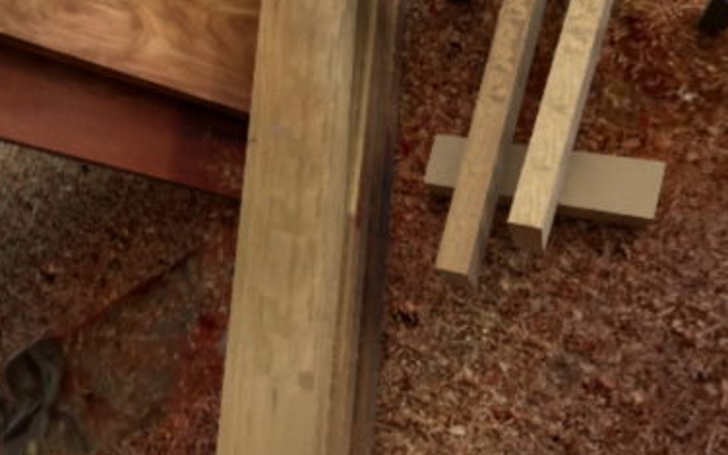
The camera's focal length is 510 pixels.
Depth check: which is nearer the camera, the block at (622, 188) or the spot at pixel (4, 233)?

block at (622, 188)

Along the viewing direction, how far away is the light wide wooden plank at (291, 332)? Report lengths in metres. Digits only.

0.745

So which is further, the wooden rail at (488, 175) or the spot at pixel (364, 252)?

spot at pixel (364, 252)

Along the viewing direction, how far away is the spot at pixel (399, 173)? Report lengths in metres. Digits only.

1.003

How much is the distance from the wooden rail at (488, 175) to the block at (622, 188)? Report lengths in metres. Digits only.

0.243

